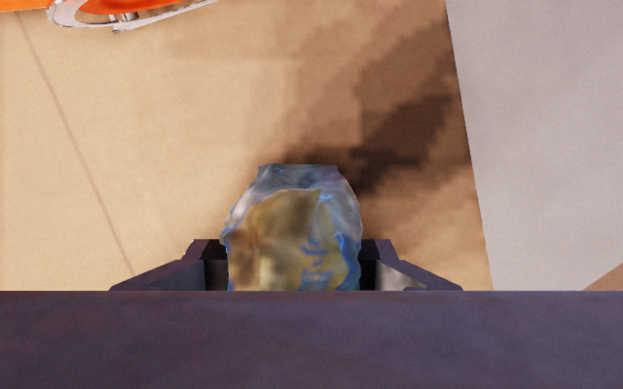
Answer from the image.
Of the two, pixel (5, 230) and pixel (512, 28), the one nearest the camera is pixel (5, 230).
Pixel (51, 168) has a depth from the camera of 0.15 m.
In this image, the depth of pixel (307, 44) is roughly 0.14 m.
